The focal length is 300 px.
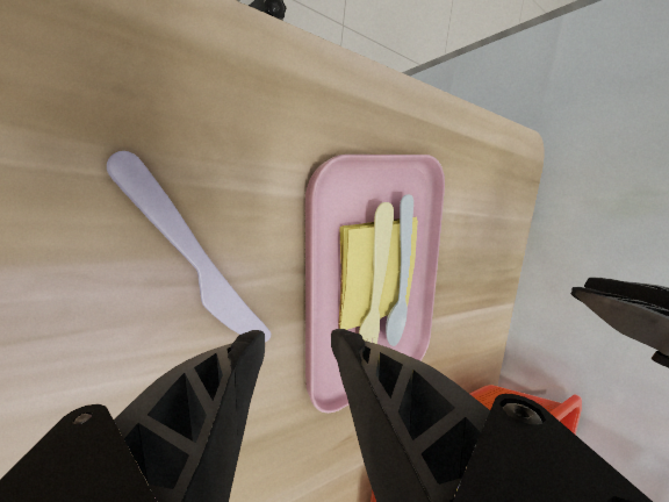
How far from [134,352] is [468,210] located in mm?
390

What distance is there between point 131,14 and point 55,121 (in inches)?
2.93

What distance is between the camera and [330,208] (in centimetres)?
26.0

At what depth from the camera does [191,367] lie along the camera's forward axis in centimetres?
7.4

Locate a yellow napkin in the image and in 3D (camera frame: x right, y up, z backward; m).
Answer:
(359, 280), at (0.019, -0.027, -0.279)

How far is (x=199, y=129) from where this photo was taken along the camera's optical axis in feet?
0.608

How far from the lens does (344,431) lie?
0.328m

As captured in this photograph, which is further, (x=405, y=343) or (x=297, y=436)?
(x=405, y=343)

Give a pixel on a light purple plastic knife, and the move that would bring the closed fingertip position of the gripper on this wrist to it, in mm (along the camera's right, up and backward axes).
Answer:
(184, 238), offset (-85, 48, -71)

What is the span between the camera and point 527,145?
1.543ft

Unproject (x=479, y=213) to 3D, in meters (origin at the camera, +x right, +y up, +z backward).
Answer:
(0.182, 0.049, -0.421)

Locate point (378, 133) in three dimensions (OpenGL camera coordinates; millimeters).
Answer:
(37, 110, -285)

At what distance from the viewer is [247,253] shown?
0.728 feet

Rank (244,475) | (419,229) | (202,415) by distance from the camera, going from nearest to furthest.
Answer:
(202,415), (244,475), (419,229)

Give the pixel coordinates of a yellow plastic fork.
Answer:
(385, 209)

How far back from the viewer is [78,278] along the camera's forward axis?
15.5 centimetres

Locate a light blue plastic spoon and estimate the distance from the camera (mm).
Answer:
(393, 323), 333 mm

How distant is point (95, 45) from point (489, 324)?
0.552m

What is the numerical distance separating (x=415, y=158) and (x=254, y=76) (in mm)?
169

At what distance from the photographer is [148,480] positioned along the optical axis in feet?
0.184

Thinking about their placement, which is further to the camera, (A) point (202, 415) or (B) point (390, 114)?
(B) point (390, 114)
